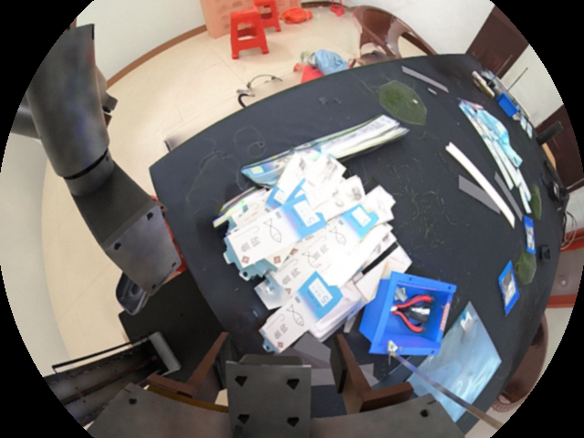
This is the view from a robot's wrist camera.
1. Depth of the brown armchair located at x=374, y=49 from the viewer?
approximately 96.5 cm
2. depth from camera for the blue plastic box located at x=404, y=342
approximately 25.5 cm
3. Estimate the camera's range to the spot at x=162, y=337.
approximately 58.6 cm
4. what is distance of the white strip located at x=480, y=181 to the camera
approximately 39.6 cm
